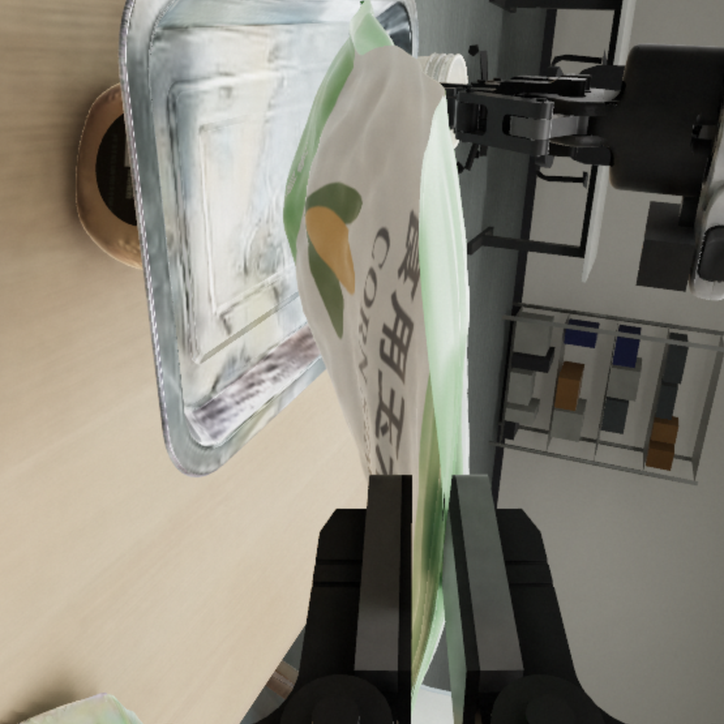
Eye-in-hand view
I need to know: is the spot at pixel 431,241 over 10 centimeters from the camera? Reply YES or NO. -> NO
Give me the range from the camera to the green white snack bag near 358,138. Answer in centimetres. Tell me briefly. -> Depth: 17.2 centimeters.
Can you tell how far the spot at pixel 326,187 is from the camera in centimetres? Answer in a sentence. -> It's about 18.4 centimeters away.
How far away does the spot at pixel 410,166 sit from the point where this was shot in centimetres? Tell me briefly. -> Around 14.1 centimeters.
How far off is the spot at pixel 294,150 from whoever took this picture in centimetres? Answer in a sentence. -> That's 35.3 centimeters.
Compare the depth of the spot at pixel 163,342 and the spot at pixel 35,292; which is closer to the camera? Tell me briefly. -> The spot at pixel 163,342, I think.
